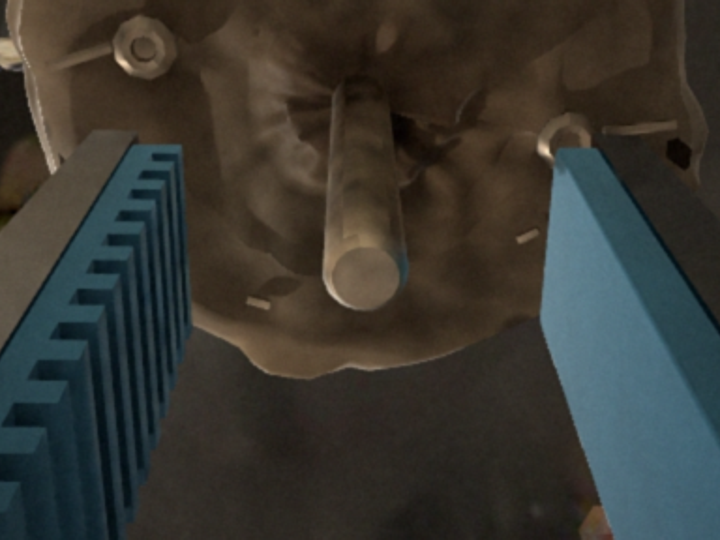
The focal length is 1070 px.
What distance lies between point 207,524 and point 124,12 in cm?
19.7

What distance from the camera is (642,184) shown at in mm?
74

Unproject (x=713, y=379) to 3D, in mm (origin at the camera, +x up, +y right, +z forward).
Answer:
(-5, 17, 51)

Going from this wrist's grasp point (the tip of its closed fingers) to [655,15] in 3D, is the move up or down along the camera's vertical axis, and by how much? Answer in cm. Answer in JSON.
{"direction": "up", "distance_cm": 2.7}

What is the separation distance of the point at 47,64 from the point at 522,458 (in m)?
0.11

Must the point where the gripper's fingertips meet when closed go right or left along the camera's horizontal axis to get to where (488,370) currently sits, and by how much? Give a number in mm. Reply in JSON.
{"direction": "right", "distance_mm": 24}

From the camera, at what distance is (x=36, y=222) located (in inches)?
2.63

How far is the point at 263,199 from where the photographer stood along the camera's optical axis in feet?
0.44

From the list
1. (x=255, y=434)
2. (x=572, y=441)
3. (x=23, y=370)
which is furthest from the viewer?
(x=255, y=434)

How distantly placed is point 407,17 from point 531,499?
0.336ft

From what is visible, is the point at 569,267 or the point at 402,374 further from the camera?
the point at 402,374

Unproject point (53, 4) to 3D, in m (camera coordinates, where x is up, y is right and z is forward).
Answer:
(0.032, -0.036, 0.127)

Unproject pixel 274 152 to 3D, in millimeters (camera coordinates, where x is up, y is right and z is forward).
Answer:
(15, -11, 133)

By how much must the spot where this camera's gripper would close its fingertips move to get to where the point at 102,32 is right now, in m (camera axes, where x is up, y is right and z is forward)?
(0.025, -0.031, 0.039)

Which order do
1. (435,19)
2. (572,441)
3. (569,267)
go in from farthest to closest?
(572,441)
(435,19)
(569,267)

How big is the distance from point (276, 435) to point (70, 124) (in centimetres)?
14.5

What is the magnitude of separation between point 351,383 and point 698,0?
4.43 inches

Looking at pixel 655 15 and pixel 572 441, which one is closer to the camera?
pixel 655 15

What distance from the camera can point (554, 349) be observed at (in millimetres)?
84

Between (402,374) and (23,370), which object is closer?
(23,370)

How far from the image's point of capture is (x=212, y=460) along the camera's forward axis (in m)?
0.29

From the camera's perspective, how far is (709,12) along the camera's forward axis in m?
0.16

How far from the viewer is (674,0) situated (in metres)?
0.13

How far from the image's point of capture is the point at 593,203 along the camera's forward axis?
7.3cm

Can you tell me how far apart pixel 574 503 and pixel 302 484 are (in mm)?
86

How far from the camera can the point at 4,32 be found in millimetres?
399

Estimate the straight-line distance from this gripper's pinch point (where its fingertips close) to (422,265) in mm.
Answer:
53
